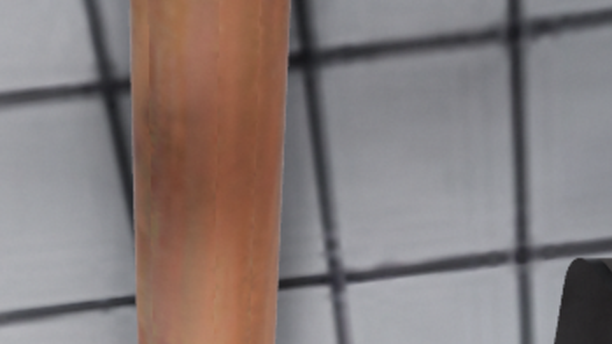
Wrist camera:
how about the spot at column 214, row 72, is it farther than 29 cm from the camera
no

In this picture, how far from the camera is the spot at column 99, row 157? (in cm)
approx. 17.6 cm

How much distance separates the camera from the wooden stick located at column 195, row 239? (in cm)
approx. 15.5 cm

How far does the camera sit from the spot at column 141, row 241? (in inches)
approx. 6.4 in

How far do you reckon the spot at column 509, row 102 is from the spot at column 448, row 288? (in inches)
approx. 1.7 in

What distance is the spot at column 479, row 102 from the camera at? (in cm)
approx. 17.8 cm

